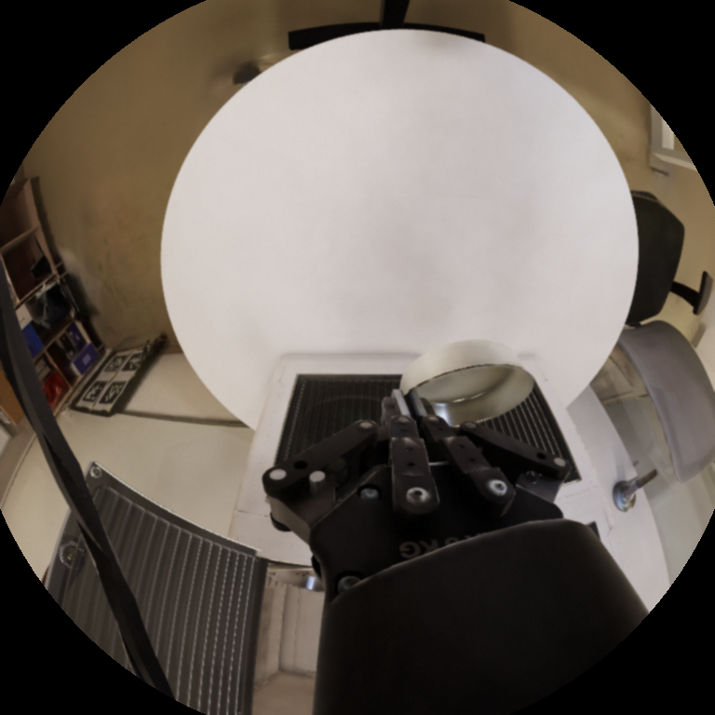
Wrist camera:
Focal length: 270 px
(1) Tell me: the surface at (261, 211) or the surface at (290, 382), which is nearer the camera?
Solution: The surface at (261, 211)
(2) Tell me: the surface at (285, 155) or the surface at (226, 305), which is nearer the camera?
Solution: The surface at (285, 155)
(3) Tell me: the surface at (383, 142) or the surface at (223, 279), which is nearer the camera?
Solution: The surface at (383, 142)
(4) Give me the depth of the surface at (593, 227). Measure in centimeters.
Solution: 26.1cm
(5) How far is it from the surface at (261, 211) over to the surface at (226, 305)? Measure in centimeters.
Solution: 16.3cm
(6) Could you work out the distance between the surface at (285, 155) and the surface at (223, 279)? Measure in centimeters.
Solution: 20.1cm
